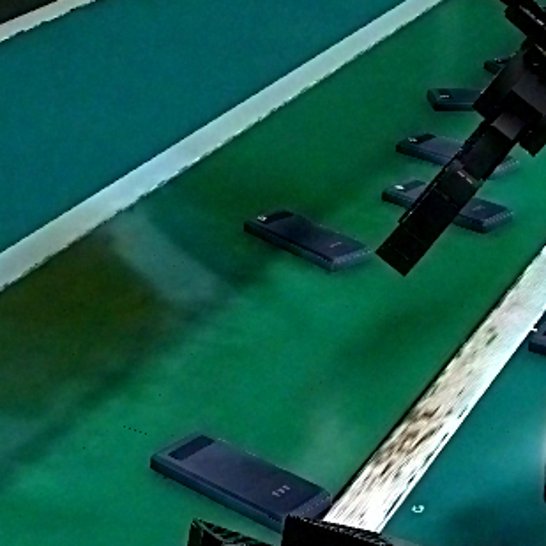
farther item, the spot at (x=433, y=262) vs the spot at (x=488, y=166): spot at (x=433, y=262)
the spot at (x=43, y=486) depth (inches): 38.5
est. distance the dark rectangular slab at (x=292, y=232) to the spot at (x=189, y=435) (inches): 13.8
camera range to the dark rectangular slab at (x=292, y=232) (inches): 52.5
